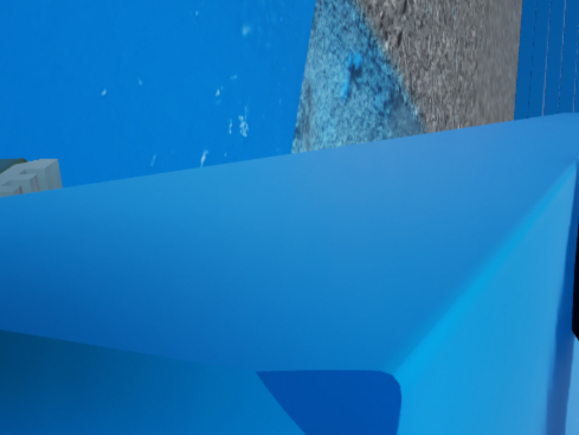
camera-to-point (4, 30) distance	21.4 cm.
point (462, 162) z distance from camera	7.7 cm.
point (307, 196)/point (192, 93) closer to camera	Point (307, 196).
